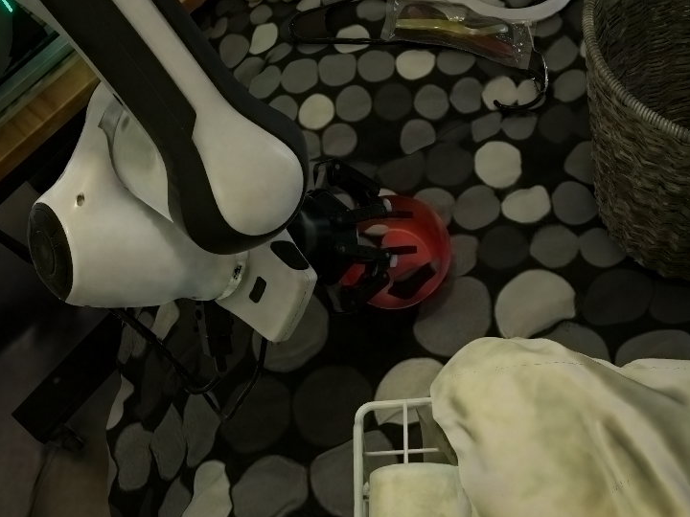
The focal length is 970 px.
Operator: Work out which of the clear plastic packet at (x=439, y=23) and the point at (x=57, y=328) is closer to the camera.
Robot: clear plastic packet at (x=439, y=23)
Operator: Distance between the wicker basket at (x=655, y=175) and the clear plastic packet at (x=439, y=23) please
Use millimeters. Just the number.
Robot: 340
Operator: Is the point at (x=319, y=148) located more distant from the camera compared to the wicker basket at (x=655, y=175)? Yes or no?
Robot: yes
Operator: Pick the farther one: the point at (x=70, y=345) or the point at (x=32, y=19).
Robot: point at (x=70, y=345)
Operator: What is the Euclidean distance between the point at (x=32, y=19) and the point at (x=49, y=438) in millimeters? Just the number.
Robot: 827
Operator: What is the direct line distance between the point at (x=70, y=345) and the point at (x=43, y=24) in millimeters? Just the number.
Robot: 863
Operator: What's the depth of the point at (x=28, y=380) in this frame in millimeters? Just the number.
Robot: 1819
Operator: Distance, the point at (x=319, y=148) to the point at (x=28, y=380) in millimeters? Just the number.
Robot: 993
